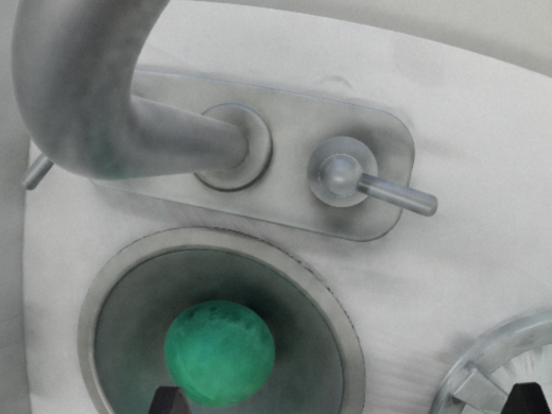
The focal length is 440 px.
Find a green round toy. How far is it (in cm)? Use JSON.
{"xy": [226, 333], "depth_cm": 22.7}
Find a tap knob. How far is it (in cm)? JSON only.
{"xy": [339, 176], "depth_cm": 13.3}
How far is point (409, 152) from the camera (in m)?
0.18
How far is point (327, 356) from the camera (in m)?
0.25
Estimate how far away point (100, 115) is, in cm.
5.7
